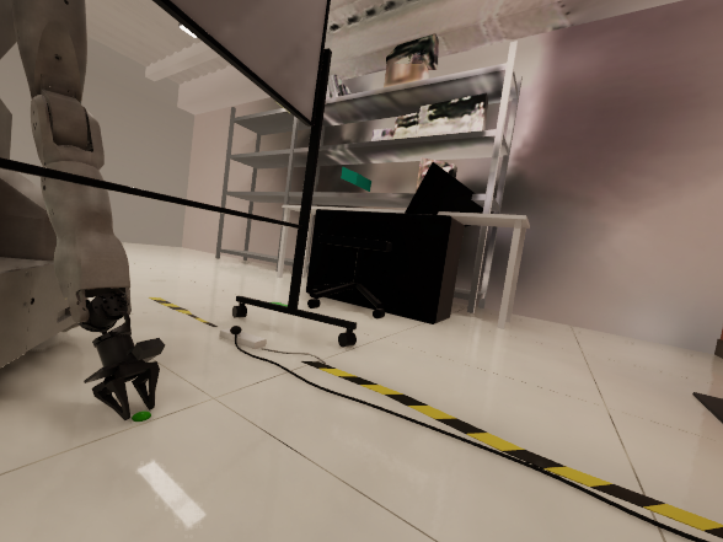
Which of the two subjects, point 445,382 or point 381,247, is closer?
point 445,382

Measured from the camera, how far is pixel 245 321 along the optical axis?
4.390 feet

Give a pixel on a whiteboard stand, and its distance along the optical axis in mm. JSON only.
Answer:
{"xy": [287, 15], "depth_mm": 979}

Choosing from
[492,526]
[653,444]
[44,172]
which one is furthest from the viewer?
[653,444]

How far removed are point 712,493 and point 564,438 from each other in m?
0.24

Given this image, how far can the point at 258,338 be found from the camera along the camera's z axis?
1052 millimetres

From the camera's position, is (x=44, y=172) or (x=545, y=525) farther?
(x=44, y=172)

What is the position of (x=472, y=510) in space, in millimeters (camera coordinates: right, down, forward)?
(173, 372, 468)

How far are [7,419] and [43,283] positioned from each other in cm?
30.2

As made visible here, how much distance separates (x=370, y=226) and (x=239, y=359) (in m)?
1.34

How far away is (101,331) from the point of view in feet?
2.02

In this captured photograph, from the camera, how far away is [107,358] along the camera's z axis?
1.882 feet

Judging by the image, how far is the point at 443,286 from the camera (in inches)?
72.34

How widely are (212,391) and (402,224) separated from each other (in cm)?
148.0

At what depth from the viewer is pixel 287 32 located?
0.99m

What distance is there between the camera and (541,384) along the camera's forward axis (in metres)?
1.07

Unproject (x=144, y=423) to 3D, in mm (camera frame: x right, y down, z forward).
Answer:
(-407, 287, 563)

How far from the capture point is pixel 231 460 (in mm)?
502
